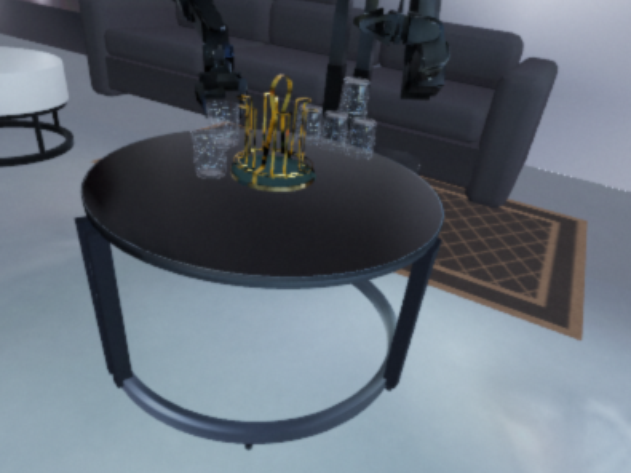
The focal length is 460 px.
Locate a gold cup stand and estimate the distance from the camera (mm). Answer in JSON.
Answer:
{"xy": [254, 178], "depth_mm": 1004}

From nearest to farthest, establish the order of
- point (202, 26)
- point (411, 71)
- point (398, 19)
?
1. point (398, 19)
2. point (202, 26)
3. point (411, 71)

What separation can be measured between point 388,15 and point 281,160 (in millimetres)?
412

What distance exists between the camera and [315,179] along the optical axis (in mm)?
1086

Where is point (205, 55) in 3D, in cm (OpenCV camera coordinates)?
(-26.9, -44.4, 114.6)

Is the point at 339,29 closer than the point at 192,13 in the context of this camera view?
No

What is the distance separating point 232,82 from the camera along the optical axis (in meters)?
1.131

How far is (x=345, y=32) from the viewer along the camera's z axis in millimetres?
1537

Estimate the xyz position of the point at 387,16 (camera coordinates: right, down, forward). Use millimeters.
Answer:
(164, -501, 1068)

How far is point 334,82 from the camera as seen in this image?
63.37 inches

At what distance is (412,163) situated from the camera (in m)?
1.870

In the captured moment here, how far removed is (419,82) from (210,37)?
0.576m

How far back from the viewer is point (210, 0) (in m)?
1.222

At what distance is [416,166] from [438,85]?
54.7 cm

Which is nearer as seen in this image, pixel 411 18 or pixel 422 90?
pixel 411 18

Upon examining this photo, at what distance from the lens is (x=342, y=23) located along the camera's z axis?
1.523 metres

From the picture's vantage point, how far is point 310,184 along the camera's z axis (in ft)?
3.483

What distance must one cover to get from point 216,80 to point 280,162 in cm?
25.1

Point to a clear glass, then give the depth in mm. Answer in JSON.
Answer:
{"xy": [355, 98], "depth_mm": 1190}
